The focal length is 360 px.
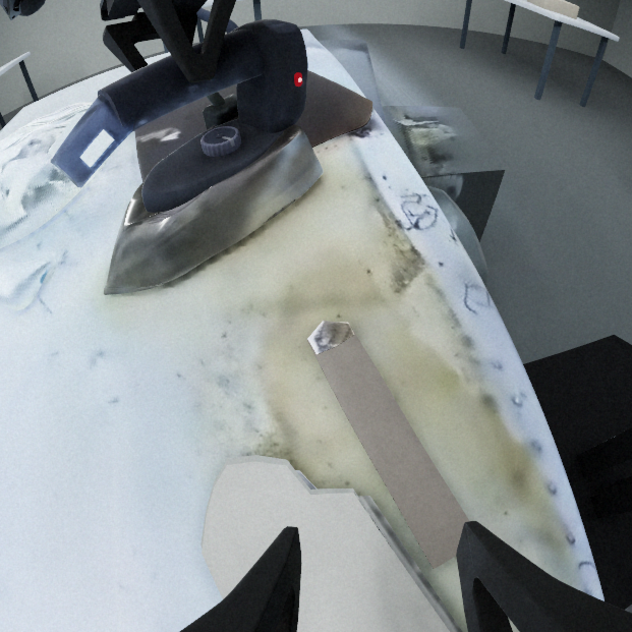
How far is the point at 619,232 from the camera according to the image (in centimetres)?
125.5

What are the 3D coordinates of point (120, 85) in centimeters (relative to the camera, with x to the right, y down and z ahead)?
(-10.4, -11.7, 14.4)

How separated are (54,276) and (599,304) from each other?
1.482 metres

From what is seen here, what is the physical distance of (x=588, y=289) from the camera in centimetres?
108.7

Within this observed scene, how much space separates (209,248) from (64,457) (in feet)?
0.512

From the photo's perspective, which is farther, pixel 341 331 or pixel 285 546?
pixel 341 331

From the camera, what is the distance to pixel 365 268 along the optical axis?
222mm

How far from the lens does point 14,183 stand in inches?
10.02

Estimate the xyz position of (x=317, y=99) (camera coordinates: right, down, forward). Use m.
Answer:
(-0.003, -0.244, 0.362)

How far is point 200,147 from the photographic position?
231mm

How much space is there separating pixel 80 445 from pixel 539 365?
80.5cm

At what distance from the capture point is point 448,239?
0.232m

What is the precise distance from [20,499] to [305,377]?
190mm

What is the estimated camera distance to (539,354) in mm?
966

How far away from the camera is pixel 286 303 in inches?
8.28

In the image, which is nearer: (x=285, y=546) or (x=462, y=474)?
(x=285, y=546)

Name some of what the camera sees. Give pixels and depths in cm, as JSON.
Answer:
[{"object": "white cloth", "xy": [27, 279], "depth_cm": 22.4}, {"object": "clothes iron", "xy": [186, 193], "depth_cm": 20.7}, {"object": "flat brown strip", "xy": [374, 409], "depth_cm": 16.9}]

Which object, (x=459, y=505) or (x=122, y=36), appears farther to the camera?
(x=122, y=36)
